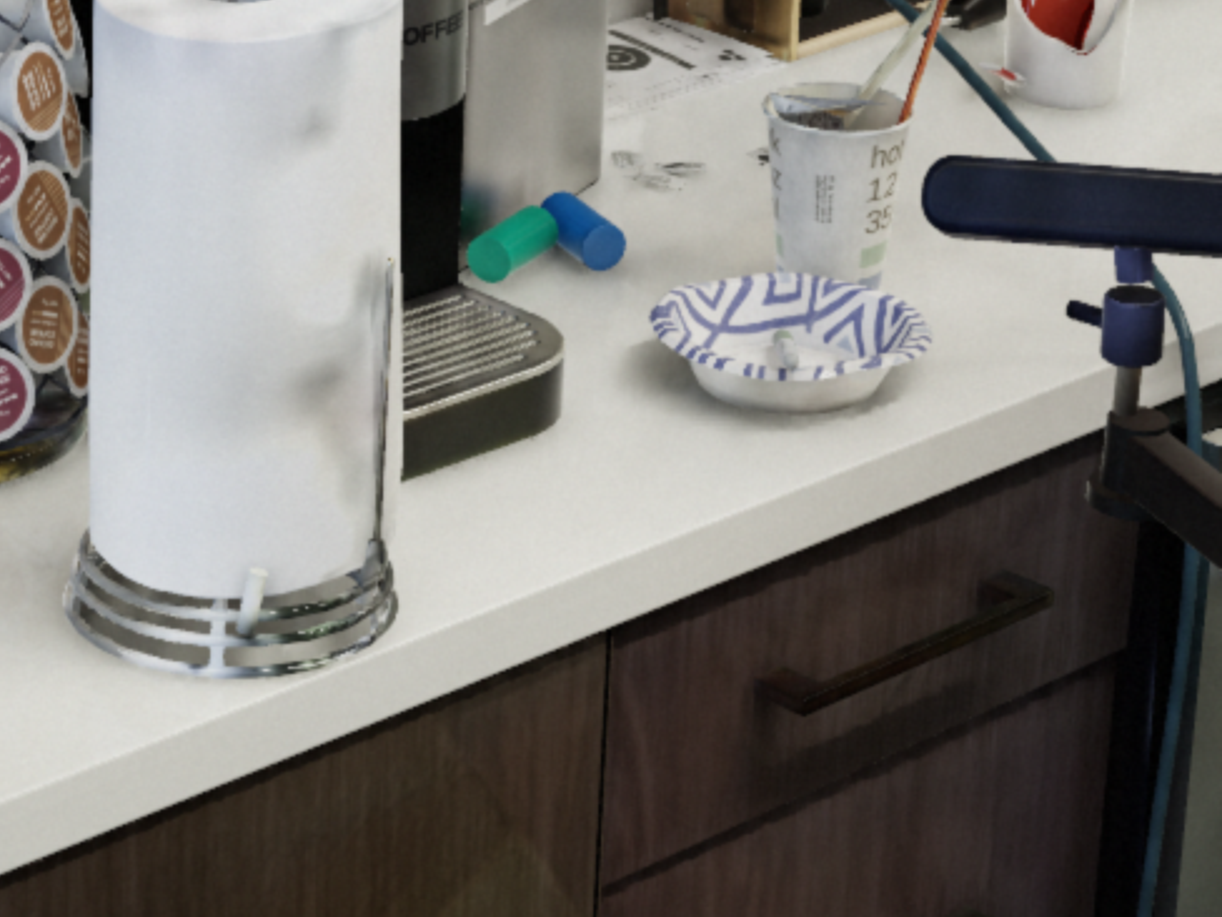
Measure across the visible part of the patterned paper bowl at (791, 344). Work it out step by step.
True span ≈ 14.9 cm
Edges: (666, 344), (930, 344)
Apparent span = 930 − 666 = 264 px
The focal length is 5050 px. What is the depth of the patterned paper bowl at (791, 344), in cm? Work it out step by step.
Depth = focal length × true span / apparent span = 5050 × 14.9 / 264 = 285.0 cm
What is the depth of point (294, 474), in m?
2.44
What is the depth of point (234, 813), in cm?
246.8
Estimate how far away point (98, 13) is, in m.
2.38
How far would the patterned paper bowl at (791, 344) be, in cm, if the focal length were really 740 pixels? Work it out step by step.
Depth = focal length × true span / apparent span = 740 × 14.9 / 264 = 41.8 cm
